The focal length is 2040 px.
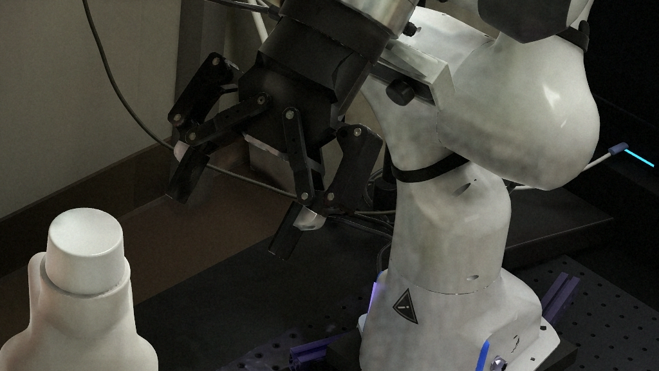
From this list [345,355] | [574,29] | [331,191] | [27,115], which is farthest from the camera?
[27,115]

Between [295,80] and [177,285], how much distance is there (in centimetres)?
87.5

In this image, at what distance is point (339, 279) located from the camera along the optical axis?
7.415 ft

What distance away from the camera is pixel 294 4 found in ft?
4.493

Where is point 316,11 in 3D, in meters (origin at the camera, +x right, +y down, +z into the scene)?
(-0.009, -0.116, 1.359)

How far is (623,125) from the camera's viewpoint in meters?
2.345

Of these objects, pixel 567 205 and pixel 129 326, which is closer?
pixel 129 326

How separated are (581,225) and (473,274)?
0.403 meters

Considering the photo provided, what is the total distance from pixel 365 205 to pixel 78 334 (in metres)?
1.201

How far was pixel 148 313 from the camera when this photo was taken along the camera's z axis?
218.1 centimetres

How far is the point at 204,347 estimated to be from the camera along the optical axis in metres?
2.145

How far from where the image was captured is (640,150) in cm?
231.2

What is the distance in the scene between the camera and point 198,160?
1410 mm

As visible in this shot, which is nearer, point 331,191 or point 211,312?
point 331,191

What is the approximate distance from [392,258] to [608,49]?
45.6 cm

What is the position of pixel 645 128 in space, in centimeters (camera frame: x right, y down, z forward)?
(36.4, -6.6, 234.4)

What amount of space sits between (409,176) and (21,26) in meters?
1.403

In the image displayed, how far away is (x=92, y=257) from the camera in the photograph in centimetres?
115.4

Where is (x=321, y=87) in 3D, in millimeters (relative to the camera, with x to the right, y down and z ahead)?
(-5, -66, 1361)

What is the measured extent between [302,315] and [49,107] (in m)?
1.215

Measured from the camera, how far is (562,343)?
2.120m

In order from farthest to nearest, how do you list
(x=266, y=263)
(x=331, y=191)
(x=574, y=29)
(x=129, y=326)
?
(x=266, y=263) > (x=574, y=29) > (x=331, y=191) > (x=129, y=326)

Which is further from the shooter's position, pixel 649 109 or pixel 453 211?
pixel 649 109
